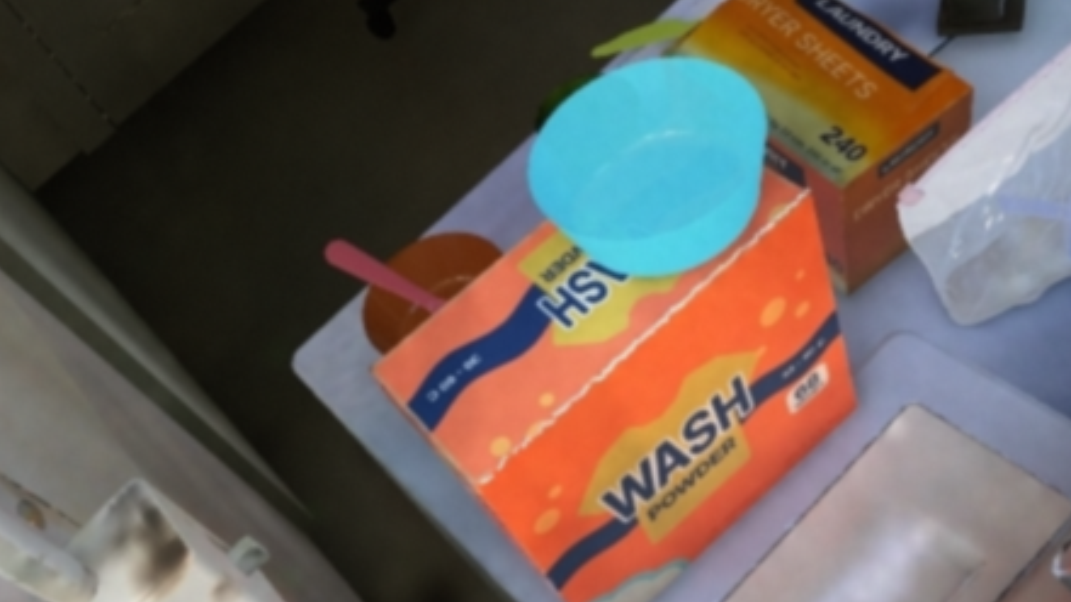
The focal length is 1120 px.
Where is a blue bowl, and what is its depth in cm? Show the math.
Location: (654, 144)
Endpoints: (575, 244), (742, 77)
Apparent size = √((742 - 575)² + (244 - 77)²) = 236 px
Real size ≈ 12.2 cm
Distance = focal length × real size / apparent size = 1120 × 12.2 / 236 = 57.9 cm
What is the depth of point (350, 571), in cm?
184.8
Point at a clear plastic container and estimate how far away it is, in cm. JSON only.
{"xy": [1043, 161], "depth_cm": 64.2}
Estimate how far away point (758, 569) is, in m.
0.68
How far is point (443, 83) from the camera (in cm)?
245.9
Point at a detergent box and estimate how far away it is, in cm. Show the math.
Location: (627, 430)
Endpoints: (483, 509), (818, 227)
Apparent size = √((818 - 483)² + (509 - 227)²) = 438 px
Real size ≈ 22.5 cm
Distance = focal length × real size / apparent size = 1120 × 22.5 / 438 = 57.5 cm
